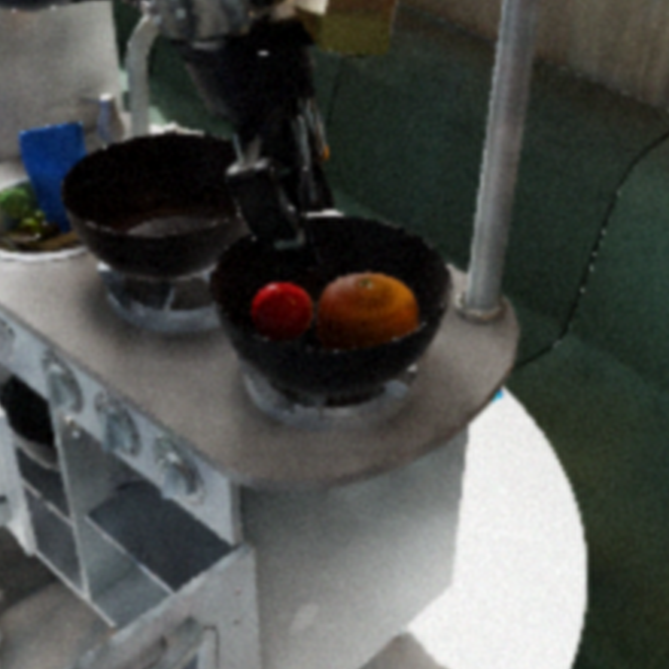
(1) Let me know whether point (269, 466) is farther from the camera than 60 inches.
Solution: no
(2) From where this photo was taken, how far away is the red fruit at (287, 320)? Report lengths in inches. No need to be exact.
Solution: 31
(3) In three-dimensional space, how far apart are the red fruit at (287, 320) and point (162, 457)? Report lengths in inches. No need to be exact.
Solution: 6
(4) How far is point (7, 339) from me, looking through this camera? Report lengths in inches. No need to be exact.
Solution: 37
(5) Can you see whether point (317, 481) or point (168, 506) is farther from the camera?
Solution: point (168, 506)
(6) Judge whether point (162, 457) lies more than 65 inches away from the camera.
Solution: no
